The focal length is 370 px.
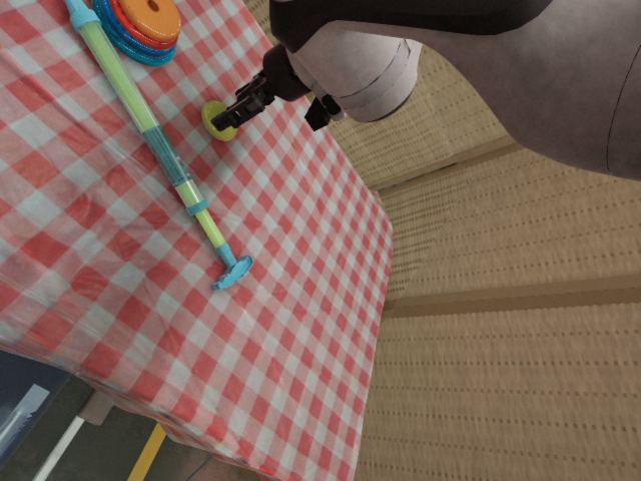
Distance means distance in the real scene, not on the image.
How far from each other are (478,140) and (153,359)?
1142 mm

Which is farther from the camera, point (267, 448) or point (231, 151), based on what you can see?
point (231, 151)

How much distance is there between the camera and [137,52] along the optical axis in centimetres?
50.9

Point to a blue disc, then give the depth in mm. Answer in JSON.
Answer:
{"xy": [135, 44], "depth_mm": 496}

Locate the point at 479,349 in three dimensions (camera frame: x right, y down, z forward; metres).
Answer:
(0.422, 0.289, 0.984)

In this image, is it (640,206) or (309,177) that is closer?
(309,177)

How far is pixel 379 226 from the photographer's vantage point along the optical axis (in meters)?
1.03

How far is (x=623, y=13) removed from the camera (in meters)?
0.20

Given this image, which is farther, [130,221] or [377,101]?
[130,221]

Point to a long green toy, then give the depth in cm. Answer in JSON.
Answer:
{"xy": [114, 64], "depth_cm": 46.2}

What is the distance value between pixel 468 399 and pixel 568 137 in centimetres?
90.7

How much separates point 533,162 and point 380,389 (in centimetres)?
81.6

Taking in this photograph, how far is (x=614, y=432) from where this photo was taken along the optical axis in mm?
778

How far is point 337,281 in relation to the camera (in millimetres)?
805

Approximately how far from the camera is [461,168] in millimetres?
1251

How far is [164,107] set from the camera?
0.54 metres

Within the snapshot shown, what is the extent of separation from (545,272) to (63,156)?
1039 mm

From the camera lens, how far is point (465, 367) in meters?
0.99

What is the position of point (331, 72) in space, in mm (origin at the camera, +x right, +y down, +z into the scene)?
(10, -165, 363)
